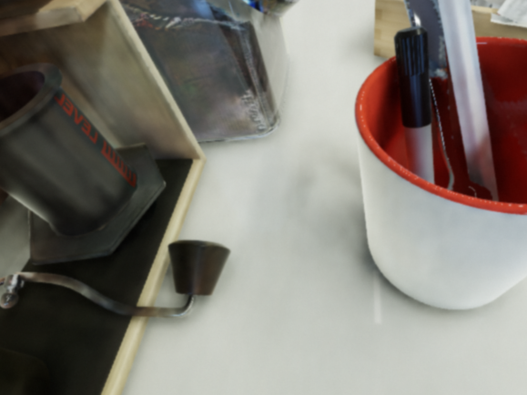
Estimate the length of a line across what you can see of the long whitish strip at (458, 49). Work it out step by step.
Physical size ≈ 1.2 cm
Opposite edges: (447, 51), (476, 47)
Size in the image = √((476 − 447)² + (51 − 47)²) = 29 px
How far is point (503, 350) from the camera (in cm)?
15.4
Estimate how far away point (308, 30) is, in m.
0.40
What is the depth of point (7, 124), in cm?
15.1
